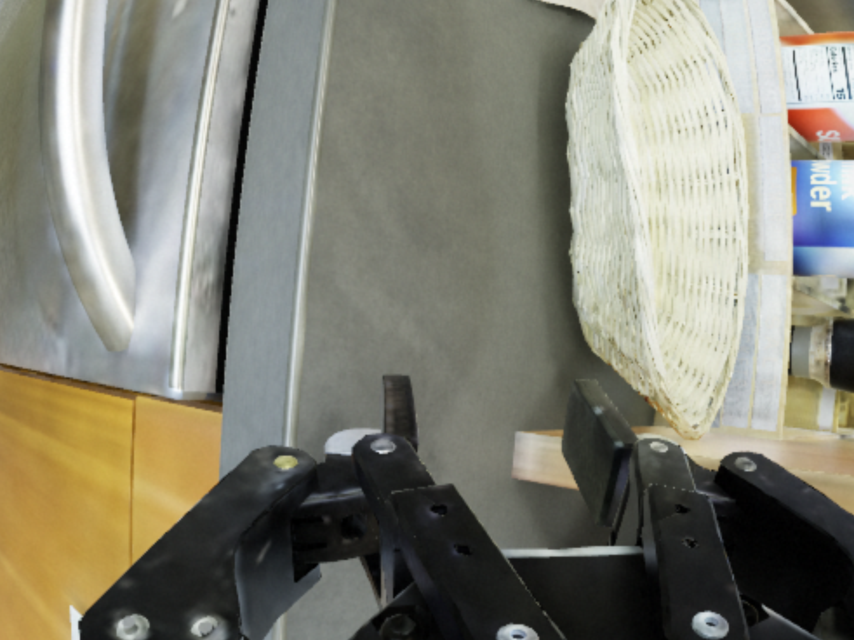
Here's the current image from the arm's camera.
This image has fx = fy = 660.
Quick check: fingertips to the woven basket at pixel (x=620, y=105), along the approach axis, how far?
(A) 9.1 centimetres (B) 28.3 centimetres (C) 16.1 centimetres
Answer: A
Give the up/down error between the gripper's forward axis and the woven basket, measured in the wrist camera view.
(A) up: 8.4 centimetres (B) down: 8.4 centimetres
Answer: A
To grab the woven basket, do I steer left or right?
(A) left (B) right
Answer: B
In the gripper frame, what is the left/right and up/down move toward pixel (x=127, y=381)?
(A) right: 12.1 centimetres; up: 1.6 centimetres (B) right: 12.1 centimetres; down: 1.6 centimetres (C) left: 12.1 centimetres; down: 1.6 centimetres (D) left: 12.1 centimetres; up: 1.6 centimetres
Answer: C
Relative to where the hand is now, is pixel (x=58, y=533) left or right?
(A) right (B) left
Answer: B
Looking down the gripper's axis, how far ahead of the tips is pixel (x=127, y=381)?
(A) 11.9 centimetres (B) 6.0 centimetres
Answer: B
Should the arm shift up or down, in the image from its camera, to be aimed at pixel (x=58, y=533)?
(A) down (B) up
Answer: A
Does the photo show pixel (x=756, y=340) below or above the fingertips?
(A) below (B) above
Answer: B
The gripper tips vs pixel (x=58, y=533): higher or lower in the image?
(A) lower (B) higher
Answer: B
